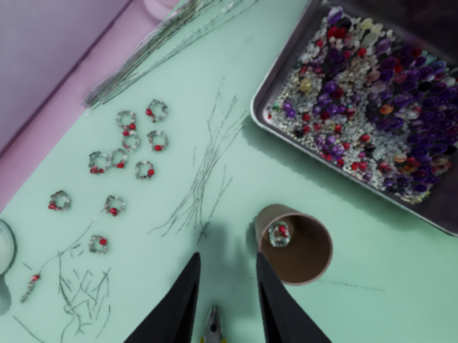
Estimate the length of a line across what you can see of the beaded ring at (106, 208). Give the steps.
True size: about 2.4 cm
Edge pixels: (112, 215), (117, 196)
Size in the image = sqrt((117 - 112)^2 + (215 - 196)^2) = 20 px
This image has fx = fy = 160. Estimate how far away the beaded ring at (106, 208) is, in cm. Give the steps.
Distance from the camera = focal length * true size / size in the image = 160 * 2.4 / 20 = 19.2 cm
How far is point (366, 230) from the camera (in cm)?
20.3
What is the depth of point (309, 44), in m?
0.19
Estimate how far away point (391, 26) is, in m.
0.19
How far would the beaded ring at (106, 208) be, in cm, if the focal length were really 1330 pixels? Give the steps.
Distance from the camera = focal length * true size / size in the image = 1330 * 2.4 / 20 = 159.6 cm
